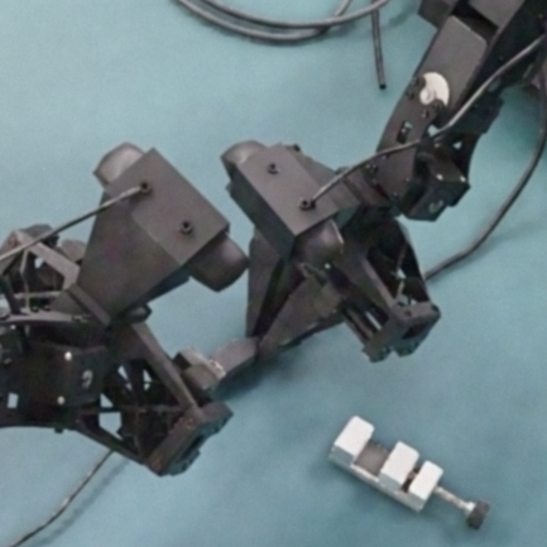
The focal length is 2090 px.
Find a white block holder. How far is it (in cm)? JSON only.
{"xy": [392, 481], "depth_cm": 128.4}
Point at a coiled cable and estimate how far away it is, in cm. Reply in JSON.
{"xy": [332, 20], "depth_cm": 148.1}
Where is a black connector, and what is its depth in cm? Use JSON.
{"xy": [235, 360], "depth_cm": 131.4}
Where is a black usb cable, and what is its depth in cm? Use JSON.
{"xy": [29, 534], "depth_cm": 123.7}
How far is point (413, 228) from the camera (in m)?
1.411
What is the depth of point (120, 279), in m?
1.042
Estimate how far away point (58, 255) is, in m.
1.107
